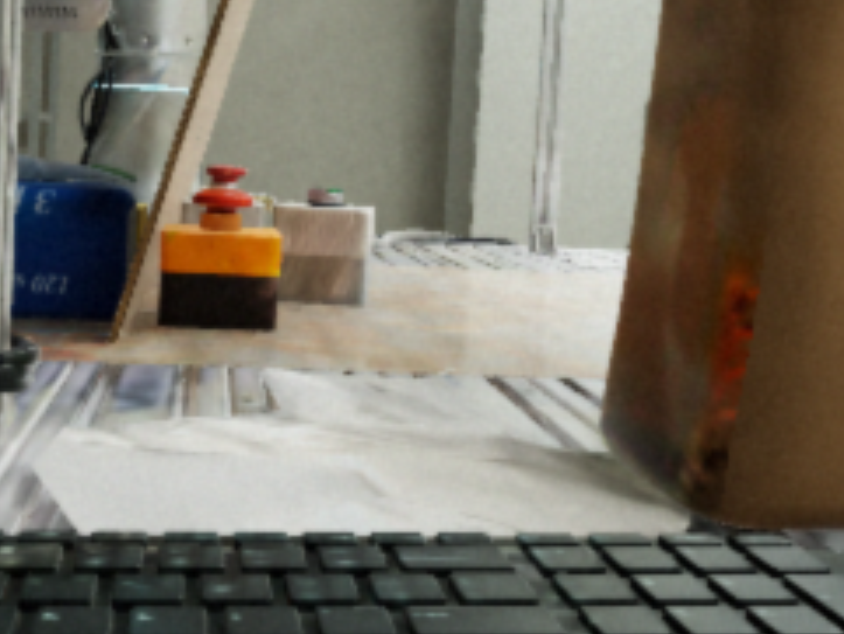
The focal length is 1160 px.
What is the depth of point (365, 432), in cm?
42.9
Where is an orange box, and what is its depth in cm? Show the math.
Location: (232, 257)
Edge pixels: (217, 328), (223, 185)
Span in pixels = √((223 − 217)² + (328 − 185)²) = 143 px
Actual span ≈ 9.1 cm
Depth = focal length × actual span / span in pixels = 1160 × 9.1 / 143 = 73.8 cm
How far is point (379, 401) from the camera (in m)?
0.477
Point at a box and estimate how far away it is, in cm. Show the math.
Location: (316, 239)
Edge pixels: (323, 190), (323, 303)
Span in pixels = 303 − 190 = 113 px
Actual span ≈ 8.7 cm
Depth = focal length × actual span / span in pixels = 1160 × 8.7 / 113 = 89.3 cm
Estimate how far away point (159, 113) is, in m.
1.260
